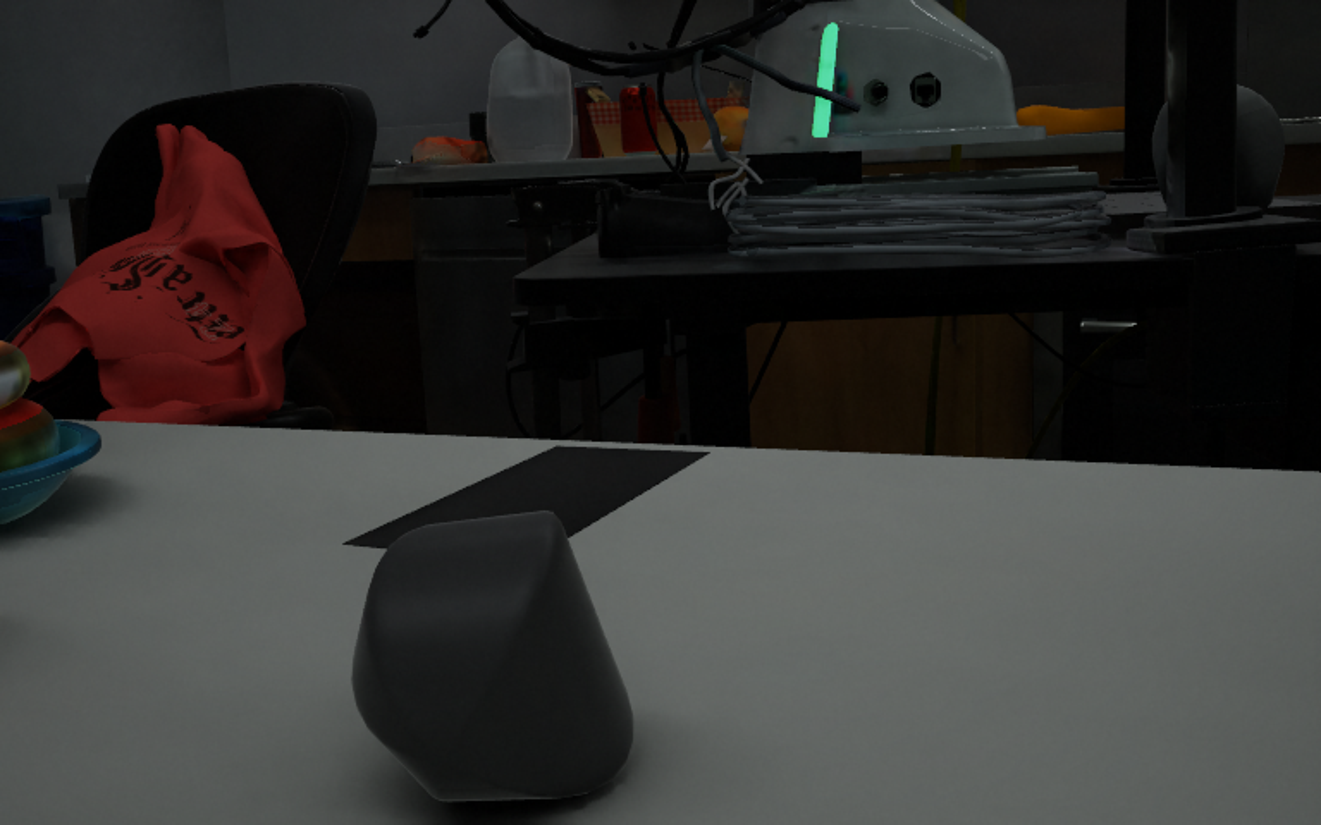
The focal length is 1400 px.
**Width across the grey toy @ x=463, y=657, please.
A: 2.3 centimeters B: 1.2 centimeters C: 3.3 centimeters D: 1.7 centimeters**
C

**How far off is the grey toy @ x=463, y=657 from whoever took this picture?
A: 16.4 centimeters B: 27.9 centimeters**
A

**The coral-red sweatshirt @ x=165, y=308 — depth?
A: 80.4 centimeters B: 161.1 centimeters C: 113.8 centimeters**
C

